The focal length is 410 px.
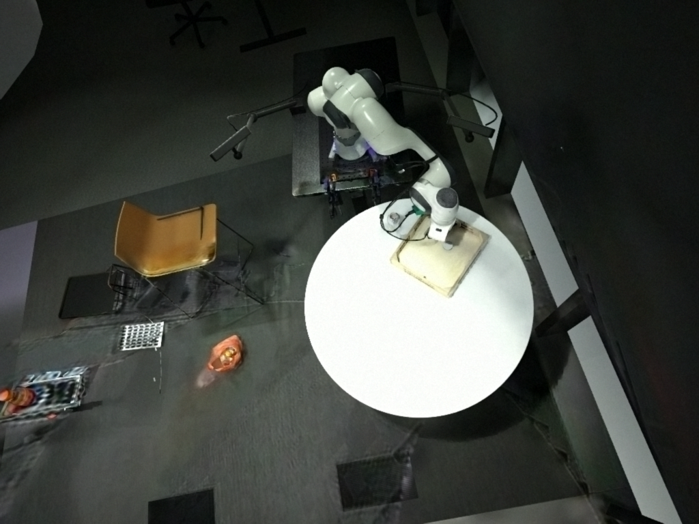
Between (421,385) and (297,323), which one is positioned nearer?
(421,385)

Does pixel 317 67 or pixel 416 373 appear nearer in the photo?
pixel 416 373

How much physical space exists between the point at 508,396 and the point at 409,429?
0.616 metres

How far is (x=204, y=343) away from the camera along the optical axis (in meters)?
2.853

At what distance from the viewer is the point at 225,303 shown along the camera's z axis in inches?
115.77

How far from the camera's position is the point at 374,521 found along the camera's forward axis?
7.470ft

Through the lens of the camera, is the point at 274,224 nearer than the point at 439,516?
No

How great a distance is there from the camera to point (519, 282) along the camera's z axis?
62.54 inches

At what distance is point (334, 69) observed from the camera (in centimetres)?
135.6

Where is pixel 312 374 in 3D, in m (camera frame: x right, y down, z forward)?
(-0.237, 0.732, 2.642)

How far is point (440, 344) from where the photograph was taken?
5.117 ft

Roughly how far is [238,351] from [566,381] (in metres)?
2.034

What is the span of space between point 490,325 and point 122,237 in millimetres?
1904

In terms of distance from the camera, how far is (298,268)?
9.673 feet

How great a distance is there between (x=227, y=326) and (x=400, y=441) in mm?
1386

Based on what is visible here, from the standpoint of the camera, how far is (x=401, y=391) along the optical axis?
152.5 centimetres

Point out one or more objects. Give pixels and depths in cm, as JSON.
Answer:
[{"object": "chair", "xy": [185, 234], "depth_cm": 238.3}, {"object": "crumpled orange wrapper", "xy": [234, 341], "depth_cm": 274.2}]

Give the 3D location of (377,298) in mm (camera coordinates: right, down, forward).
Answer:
(113, 149, 1669)
